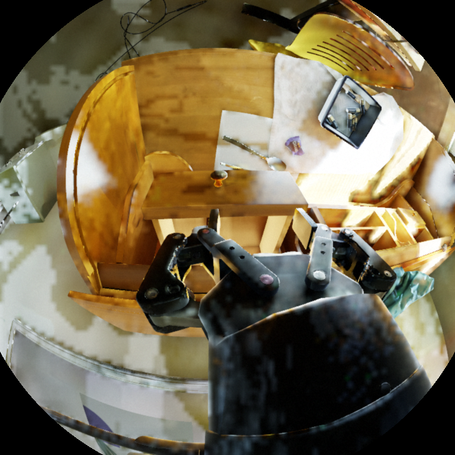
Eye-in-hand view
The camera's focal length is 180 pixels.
1. From what the wrist cam shows, up or down to be dead-on the white paper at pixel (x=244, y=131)?
A. up
B. down
A
2. What's the distance from the claw tips to the spoon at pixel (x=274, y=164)?
A. 659 millimetres
B. 403 millimetres
B
3. how far till the fingertips are even with the purple packet at pixel (x=295, y=144)
A. 350 millimetres
B. 182 millimetres
C. 671 millimetres
D. 1289 millimetres
A
4. how much do i slide the jaws over and up or down so they're lined up on the purple packet at pixel (x=295, y=144)
A. right by 176 millimetres and down by 60 millimetres
B. right by 176 millimetres and up by 60 millimetres
C. left by 176 millimetres and up by 60 millimetres
D. left by 176 millimetres and down by 60 millimetres
B
5. In this image, how far are the gripper's fingertips from the surface at (x=238, y=239)?
A. 202 millimetres
B. 293 millimetres
A
